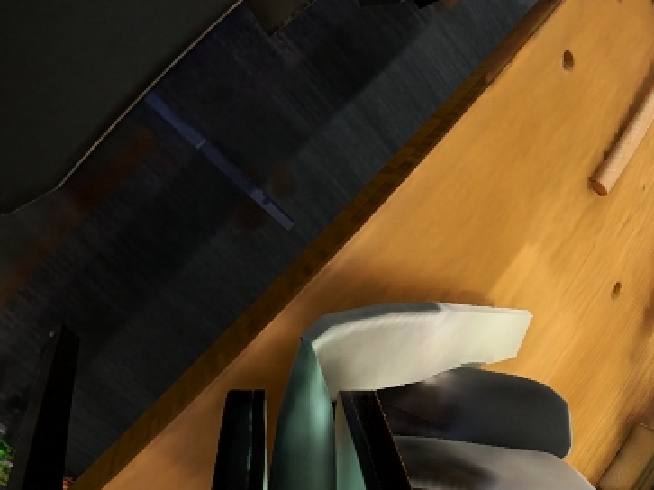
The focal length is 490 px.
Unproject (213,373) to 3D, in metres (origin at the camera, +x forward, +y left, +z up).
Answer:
(0.163, 0.039, -0.045)

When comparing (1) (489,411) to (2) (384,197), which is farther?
(2) (384,197)

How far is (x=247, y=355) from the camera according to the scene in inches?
6.43

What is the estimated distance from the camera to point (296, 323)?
16.9 centimetres

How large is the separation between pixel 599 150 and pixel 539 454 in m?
0.166

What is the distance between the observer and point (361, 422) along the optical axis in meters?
0.079

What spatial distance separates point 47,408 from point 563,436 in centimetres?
55.0

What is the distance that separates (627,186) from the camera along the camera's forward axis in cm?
24.7

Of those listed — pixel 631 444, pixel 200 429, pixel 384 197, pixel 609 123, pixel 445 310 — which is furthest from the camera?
pixel 631 444

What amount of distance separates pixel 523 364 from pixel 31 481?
0.411 m

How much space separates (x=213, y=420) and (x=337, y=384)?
0.252 ft

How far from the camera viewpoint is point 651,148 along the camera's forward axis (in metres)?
0.257

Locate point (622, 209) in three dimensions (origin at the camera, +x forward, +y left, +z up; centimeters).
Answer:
(24.7, -17.1, 2.0)

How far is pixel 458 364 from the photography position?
15.7cm

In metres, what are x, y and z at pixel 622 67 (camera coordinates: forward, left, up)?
(0.235, -0.173, 0.100)

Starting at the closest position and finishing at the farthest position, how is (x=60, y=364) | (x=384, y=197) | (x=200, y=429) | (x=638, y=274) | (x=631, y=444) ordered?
(x=200, y=429) → (x=384, y=197) → (x=638, y=274) → (x=631, y=444) → (x=60, y=364)

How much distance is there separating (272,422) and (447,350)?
7.2 centimetres

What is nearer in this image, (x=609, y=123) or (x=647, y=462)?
(x=609, y=123)

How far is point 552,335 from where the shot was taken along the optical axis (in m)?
0.232

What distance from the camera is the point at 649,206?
26.2 cm

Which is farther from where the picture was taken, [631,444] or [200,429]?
[631,444]

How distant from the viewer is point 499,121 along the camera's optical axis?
0.197 metres

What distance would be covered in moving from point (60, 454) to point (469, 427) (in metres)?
0.467
